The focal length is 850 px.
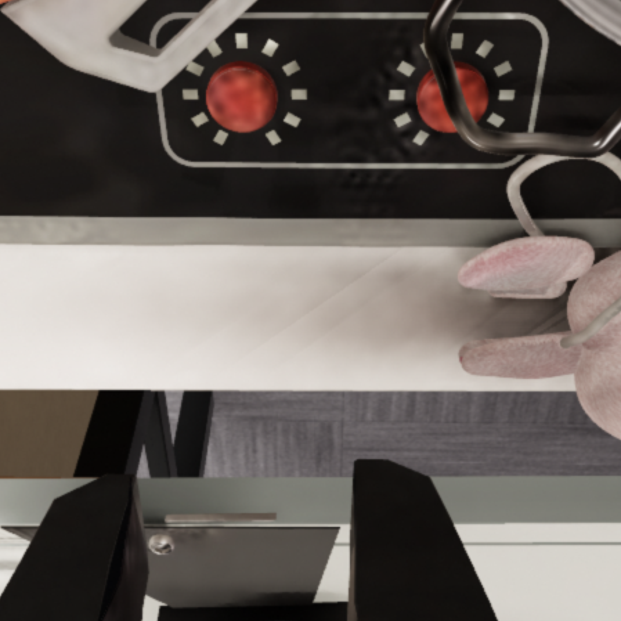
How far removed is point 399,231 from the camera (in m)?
0.166

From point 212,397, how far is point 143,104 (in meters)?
0.925

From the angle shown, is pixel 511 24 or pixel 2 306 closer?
pixel 511 24

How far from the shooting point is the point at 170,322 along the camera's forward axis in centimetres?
18.7

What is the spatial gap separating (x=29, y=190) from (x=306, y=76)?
5.8cm

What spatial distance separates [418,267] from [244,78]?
0.183 feet

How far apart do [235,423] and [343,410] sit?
0.474ft

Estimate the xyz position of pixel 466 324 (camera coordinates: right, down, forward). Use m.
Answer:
(0.034, 0.003, 0.186)

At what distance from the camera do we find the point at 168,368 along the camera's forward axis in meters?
0.195

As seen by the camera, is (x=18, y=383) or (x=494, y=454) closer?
(x=18, y=383)

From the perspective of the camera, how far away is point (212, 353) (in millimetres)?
192

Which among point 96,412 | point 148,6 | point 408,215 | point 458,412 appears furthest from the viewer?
point 458,412

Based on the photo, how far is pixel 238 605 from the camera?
0.302 metres

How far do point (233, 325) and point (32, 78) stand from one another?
0.219 feet

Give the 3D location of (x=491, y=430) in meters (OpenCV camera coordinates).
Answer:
(0.239, 0.159, 1.125)

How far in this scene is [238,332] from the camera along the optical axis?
0.188 m

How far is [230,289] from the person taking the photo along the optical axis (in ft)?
0.594

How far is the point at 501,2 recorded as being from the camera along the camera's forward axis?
0.454 ft

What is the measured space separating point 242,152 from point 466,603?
90mm

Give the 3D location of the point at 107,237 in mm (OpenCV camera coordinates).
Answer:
(-40, -14, 168)

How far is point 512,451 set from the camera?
115.0 centimetres

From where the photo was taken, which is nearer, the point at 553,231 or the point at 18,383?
the point at 553,231

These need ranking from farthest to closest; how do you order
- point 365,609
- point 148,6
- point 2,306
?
1. point 2,306
2. point 148,6
3. point 365,609
